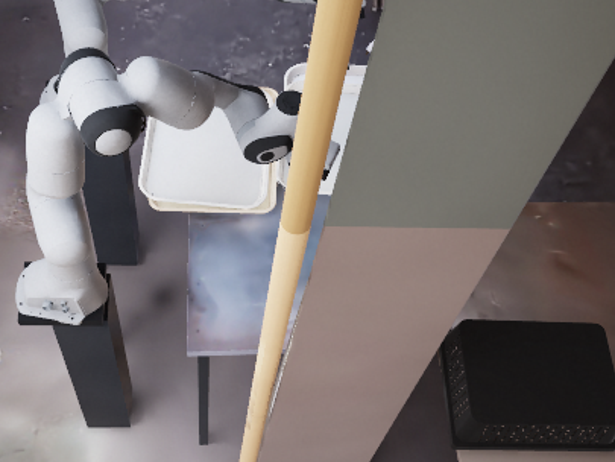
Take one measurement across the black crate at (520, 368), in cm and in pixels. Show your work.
Actual size ≈ 29.7 cm
Opposite edges: (532, 321), (532, 451)
Size in the image = 451 - 321 = 130 px
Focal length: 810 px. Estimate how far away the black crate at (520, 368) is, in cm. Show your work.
Depth = focal length × actual size / size in the image = 810 × 29.7 / 130 = 185.1 cm
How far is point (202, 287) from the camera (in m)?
2.12
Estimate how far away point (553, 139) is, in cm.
111.9
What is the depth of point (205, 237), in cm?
218.6
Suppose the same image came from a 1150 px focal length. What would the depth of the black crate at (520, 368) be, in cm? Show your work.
Depth = focal length × actual size / size in the image = 1150 × 29.7 / 130 = 262.7 cm
